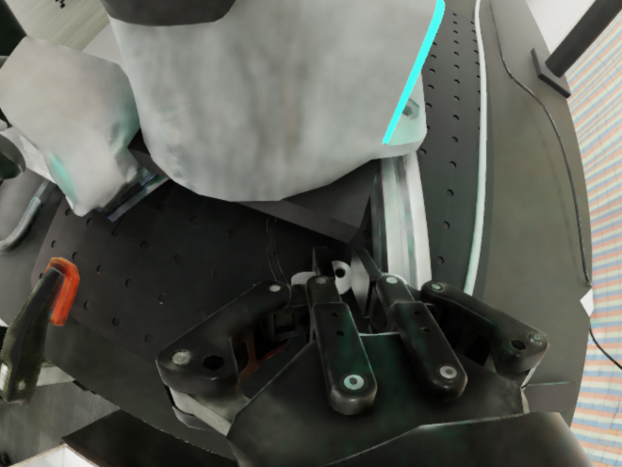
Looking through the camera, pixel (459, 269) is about 179 millimetres away.
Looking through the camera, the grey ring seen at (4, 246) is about 156 millimetres away.
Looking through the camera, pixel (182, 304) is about 159 millimetres away.
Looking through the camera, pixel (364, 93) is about 100 millimetres away.
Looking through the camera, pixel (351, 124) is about 112 millimetres away.
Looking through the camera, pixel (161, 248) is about 168 millimetres away.
